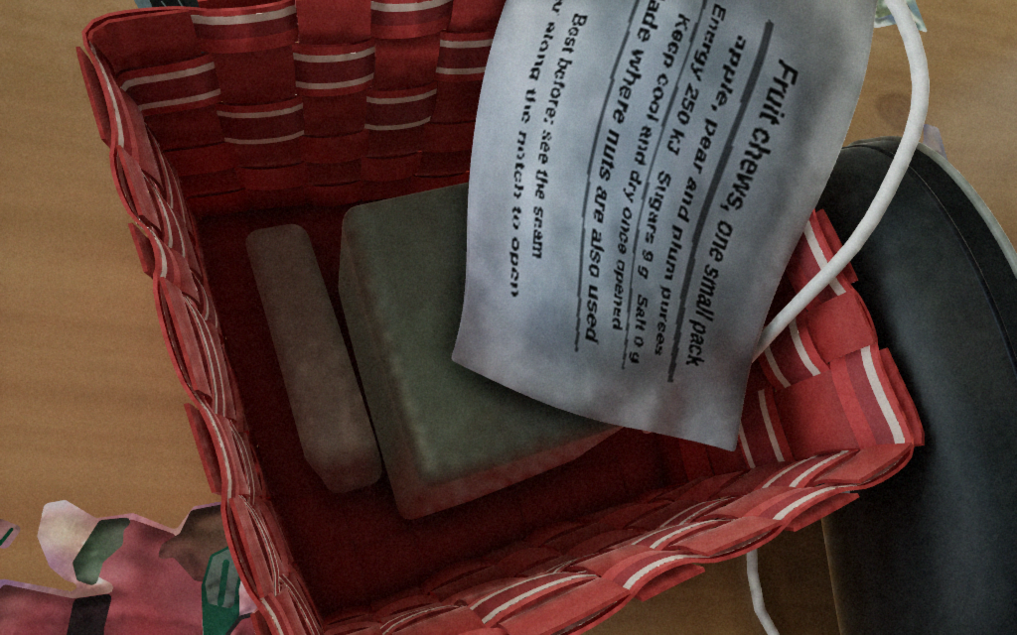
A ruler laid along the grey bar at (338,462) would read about 68mm.
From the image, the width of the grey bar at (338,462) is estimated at 15mm.
